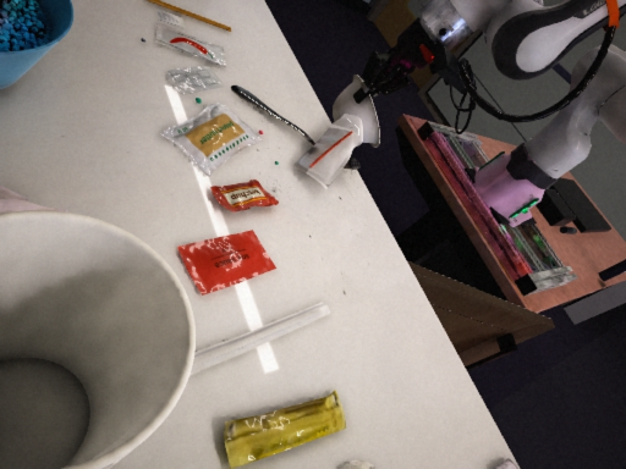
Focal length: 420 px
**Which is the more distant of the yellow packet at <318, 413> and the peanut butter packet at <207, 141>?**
The peanut butter packet.

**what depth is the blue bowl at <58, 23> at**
355 mm.

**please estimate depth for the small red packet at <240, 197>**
422 mm.

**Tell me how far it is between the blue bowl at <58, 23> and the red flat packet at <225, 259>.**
245 mm.

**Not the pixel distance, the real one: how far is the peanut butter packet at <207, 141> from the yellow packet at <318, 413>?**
290 mm.

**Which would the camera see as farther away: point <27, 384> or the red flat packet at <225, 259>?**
The red flat packet at <225, 259>.

